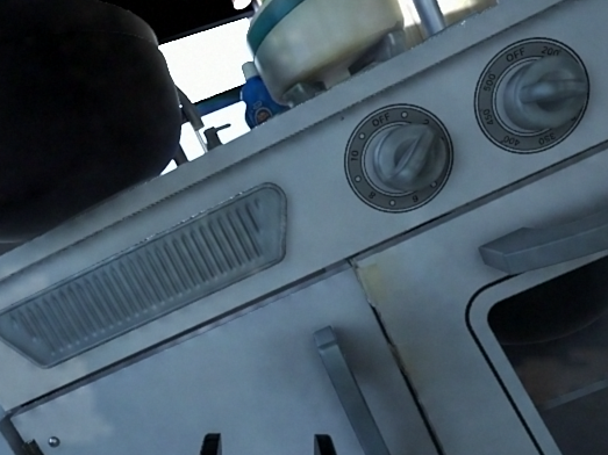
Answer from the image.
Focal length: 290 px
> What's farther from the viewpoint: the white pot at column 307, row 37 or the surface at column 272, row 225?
white pot at column 307, row 37
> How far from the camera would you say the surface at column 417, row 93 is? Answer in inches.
6.3
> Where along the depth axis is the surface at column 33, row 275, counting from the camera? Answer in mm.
148
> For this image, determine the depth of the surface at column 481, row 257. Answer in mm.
181
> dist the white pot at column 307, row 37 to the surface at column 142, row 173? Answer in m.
0.145
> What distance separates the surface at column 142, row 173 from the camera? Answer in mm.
150
